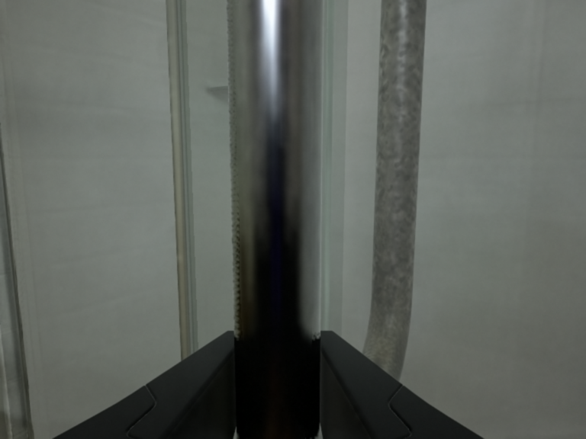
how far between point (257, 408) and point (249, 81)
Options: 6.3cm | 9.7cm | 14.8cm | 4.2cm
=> 6.3cm
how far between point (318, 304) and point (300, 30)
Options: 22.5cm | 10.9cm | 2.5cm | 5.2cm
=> 5.2cm
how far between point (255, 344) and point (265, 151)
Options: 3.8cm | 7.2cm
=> 3.8cm
